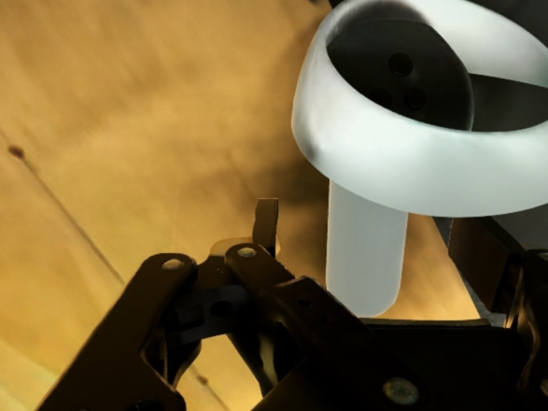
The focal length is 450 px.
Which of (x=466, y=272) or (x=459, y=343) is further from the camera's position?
(x=466, y=272)

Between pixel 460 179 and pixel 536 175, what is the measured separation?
23 millimetres

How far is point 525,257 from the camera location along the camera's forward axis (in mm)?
117

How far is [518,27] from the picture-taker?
6.16 inches

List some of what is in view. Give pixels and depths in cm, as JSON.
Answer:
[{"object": "controller", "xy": [386, 146], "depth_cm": 12.6}]

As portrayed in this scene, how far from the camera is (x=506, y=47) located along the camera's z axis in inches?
6.25

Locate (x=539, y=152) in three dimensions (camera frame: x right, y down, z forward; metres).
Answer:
(0.077, -0.015, 0.128)

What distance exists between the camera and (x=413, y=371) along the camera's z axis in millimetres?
72

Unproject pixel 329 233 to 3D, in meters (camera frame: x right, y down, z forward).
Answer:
(0.023, 0.012, 0.184)

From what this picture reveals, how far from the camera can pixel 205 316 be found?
0.114m

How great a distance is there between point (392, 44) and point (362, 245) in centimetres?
7.3

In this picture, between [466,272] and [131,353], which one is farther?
[466,272]

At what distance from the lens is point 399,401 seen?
6.8cm

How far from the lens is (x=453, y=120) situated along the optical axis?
152 mm

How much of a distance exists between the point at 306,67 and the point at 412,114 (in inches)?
1.54

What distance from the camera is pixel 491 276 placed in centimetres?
13.3

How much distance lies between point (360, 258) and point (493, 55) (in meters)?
0.088

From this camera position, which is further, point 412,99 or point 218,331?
point 412,99
